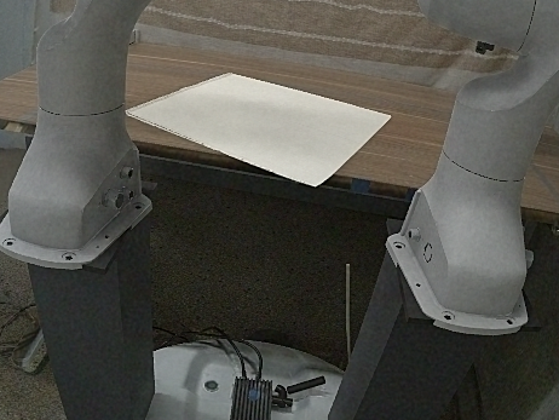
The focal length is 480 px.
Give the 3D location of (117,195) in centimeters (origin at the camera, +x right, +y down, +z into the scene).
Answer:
(-18.4, -1.5, 52.3)

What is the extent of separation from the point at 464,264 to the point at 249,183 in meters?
1.967

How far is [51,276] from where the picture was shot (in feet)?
1.971

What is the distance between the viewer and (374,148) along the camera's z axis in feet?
2.946

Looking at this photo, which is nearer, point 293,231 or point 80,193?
point 80,193

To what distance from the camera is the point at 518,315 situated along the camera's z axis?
50.4cm

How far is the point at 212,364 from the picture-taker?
105.6cm

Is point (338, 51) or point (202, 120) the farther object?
point (338, 51)

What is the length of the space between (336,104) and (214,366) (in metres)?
0.670

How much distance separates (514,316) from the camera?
502 millimetres

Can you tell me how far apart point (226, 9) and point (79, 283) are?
1041mm

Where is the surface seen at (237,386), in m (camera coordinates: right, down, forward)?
(-0.085, 0.378, 0.970)

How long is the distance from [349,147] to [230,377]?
572 millimetres

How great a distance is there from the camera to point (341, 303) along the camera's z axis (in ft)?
5.892

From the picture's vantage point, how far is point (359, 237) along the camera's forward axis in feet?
7.230

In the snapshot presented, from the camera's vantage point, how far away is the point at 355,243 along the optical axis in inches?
84.86

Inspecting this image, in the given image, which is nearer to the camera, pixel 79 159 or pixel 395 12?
pixel 79 159

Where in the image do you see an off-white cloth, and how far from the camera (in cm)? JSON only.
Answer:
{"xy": [276, 134], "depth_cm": 88.4}
